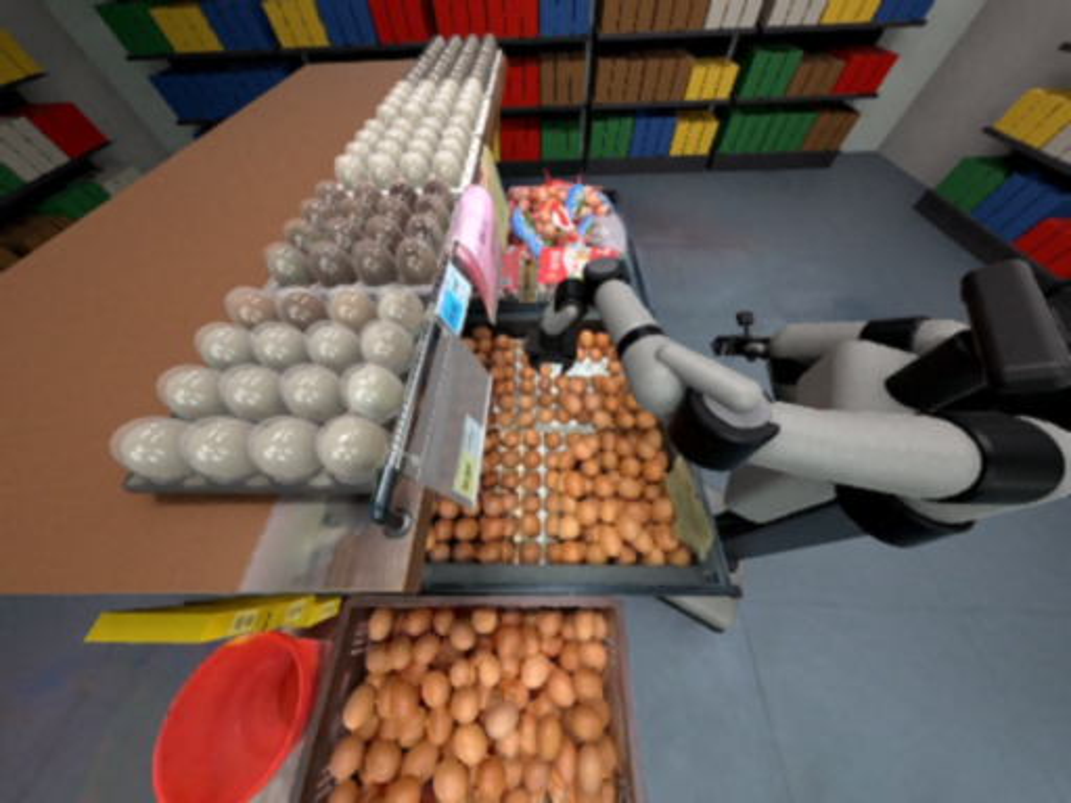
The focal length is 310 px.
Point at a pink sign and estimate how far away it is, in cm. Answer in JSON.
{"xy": [482, 245], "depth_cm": 37.0}
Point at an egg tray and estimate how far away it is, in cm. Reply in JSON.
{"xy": [295, 348], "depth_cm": 26.3}
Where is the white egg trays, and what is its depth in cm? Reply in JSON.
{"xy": [542, 540], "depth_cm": 62.4}
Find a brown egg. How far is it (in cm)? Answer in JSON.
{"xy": [490, 787], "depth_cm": 43.6}
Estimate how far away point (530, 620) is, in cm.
58.1
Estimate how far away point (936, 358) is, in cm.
36.7
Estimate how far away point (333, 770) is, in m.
0.45
